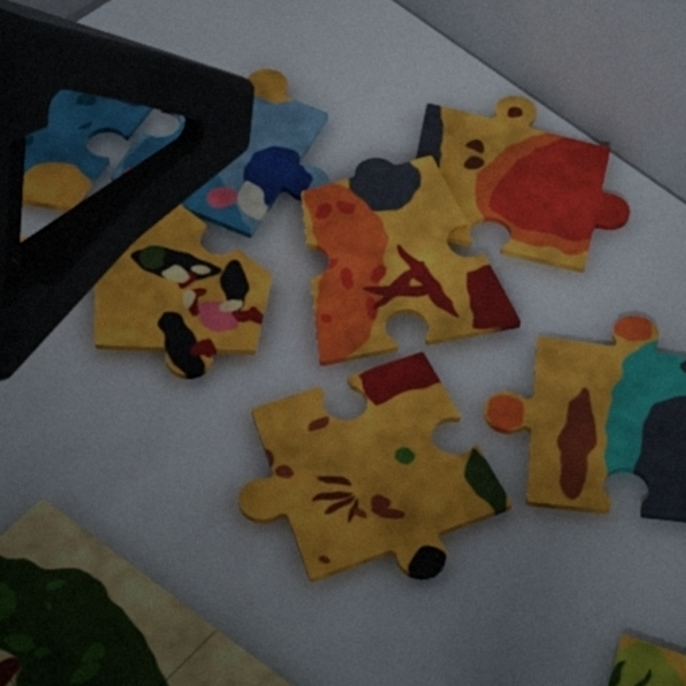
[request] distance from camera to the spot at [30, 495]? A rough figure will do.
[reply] 21 inches
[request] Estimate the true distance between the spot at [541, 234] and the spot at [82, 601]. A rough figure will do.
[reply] 7 inches
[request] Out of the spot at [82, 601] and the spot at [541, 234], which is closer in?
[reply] the spot at [82, 601]
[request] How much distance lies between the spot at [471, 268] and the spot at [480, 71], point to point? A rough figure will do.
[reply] 3 inches
